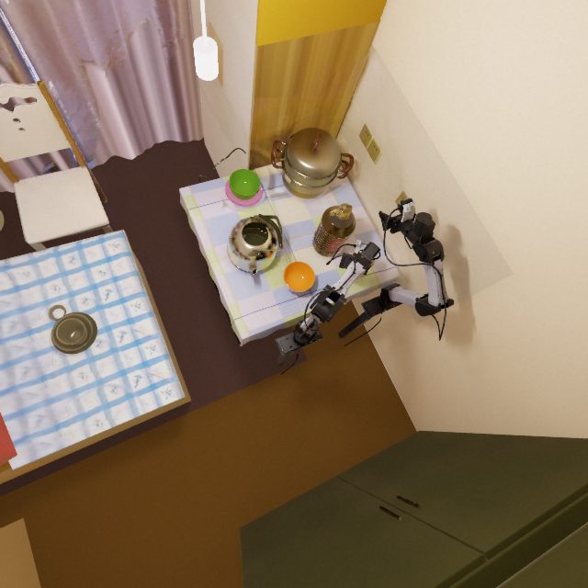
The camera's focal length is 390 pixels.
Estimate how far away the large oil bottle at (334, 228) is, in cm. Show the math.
Actual size ~ 15.2 cm
Edge pixels: (319, 221), (349, 236)
Size in pixels = sqrt((349 - 319)**2 + (236 - 221)**2) = 34 px
Distance from the camera = focal length * actual size / size in pixels = 390 * 15.2 / 34 = 174.4 cm
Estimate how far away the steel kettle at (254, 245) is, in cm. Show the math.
Actual size ~ 27.6 cm
Edge pixels: (254, 214), (254, 274)
Size in pixels = 274 - 214 = 60 px
Distance from the camera = focal length * actual size / size in pixels = 390 * 27.6 / 60 = 179.4 cm
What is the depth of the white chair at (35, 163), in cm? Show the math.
Actual size ~ 40.1 cm
Edge pixels: (5, 174), (79, 149)
Size in pixels = sqrt((79 - 5)**2 + (174 - 149)**2) = 78 px
Distance from the camera = focal length * actual size / size in pixels = 390 * 40.1 / 78 = 200.5 cm
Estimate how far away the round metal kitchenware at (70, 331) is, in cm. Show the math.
Actual size ~ 13.6 cm
Edge pixels: (56, 331), (87, 331)
Size in pixels = 87 - 56 = 31 px
Distance from the camera = focal length * actual size / size in pixels = 390 * 13.6 / 31 = 171.1 cm
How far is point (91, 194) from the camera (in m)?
2.17
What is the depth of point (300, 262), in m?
1.83
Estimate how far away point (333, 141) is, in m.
1.82
